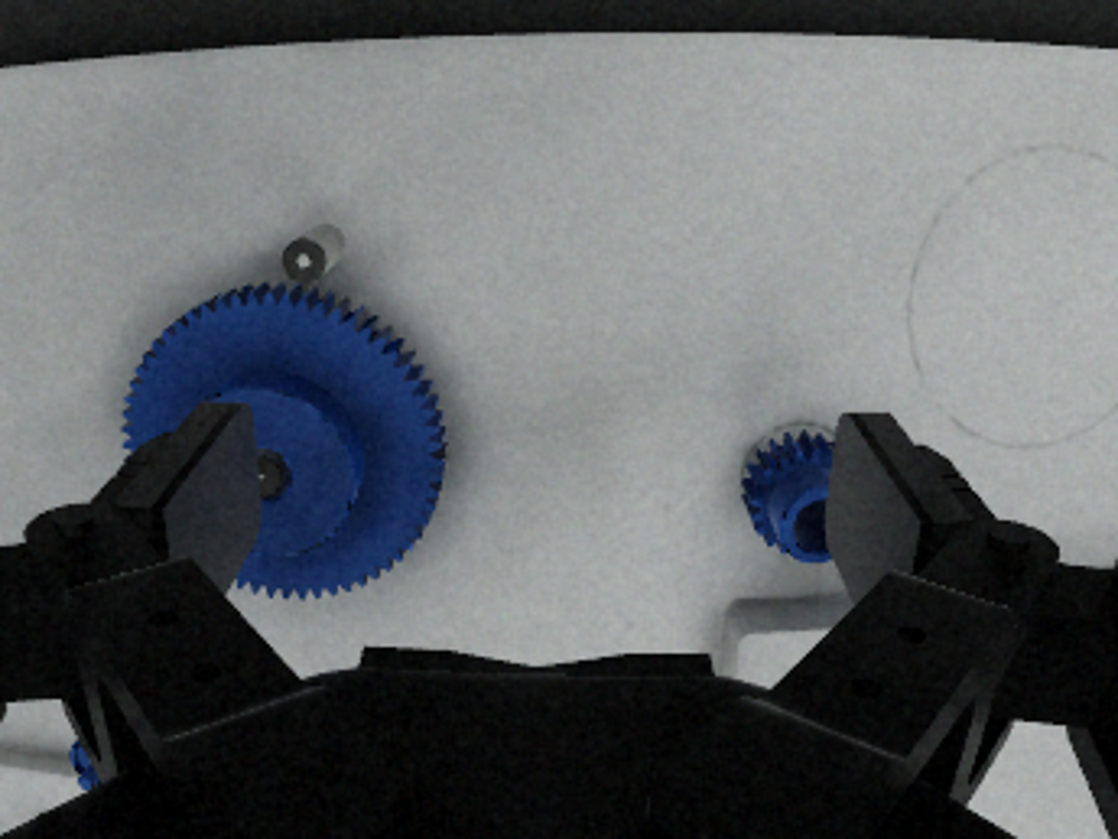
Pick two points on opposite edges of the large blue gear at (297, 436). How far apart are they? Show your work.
True size ≈ 6.1 cm
Edge pixels: (186, 312), (402, 553)
Size in the image = sqrt((402 - 186)^2 + (553 - 312)^2) = 324 px
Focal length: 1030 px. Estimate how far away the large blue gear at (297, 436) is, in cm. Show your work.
Distance from the camera = focal length * true size / size in the image = 1030 * 6.1 / 324 = 19.4 cm
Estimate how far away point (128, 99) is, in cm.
18.6
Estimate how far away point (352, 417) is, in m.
0.186
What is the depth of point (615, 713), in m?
0.077
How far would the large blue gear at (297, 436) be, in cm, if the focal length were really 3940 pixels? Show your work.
Distance from the camera = focal length * true size / size in the image = 3940 * 6.1 / 324 = 74.2 cm
